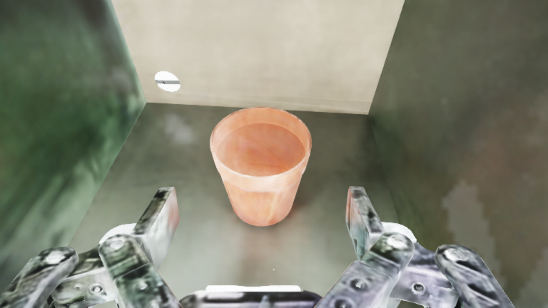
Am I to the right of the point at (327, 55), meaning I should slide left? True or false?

false

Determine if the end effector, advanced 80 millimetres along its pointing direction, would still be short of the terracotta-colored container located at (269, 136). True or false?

true

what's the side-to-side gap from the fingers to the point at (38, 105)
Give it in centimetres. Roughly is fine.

16 centimetres left

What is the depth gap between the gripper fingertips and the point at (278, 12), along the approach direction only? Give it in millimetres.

177 millimetres

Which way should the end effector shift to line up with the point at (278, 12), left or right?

right

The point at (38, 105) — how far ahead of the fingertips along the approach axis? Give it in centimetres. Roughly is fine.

6 centimetres

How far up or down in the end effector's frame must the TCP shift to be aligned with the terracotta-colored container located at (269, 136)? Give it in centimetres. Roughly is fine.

1 centimetre down

